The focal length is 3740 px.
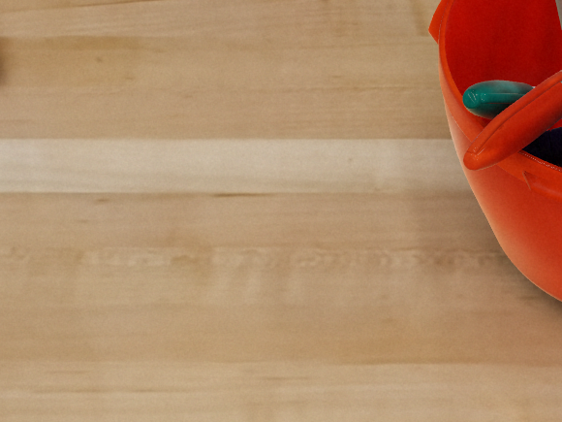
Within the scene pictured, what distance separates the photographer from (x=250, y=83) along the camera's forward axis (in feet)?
4.216

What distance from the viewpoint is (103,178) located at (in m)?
1.254

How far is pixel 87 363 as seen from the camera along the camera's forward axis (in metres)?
1.193

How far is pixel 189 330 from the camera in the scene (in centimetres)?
120.2

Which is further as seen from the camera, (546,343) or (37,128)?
(37,128)

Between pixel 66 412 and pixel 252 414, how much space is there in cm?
5.9

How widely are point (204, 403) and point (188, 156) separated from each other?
114mm

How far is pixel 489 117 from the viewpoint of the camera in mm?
1139

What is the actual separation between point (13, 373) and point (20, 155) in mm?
101

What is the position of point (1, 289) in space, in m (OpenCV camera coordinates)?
(-0.091, 0.026, 1.218)

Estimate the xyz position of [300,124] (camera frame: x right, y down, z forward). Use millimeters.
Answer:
(7, -29, 1269)

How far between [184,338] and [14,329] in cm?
5.5

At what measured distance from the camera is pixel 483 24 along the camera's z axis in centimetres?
121.7

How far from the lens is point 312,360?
3.904 ft

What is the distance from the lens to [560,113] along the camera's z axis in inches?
45.02

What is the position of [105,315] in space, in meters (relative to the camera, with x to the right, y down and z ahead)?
(-0.057, 0.034, 1.208)

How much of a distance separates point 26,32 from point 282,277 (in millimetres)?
153

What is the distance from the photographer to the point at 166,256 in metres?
1.226

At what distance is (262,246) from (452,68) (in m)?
0.089
